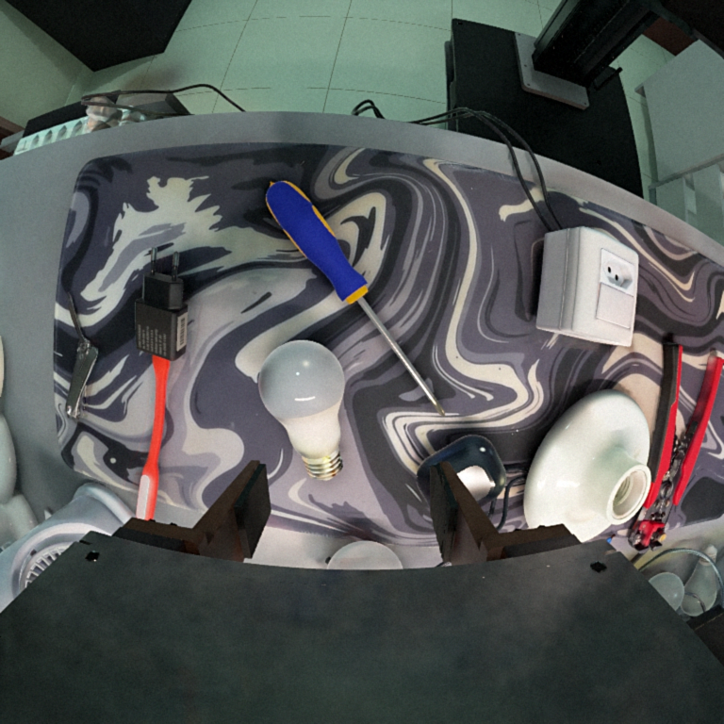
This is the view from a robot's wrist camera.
fingertip-to-black usb charger at (164,312) displacement (mm; count right and down and forward as positive): (-123, -78, +71)
point (417,492) along-axis offset from the fingertips (mm): 97
point (417,492) lateral side relative to the gripper: right
range to point (471,294) from gripper tips (mm): 157
EE-frame delta to point (627,388) (mm; count right and down and forward as positive): (+232, -17, +99)
point (417,492) vert. offset from the gripper's centerline, wrist cam (mm; count down as positive): +59
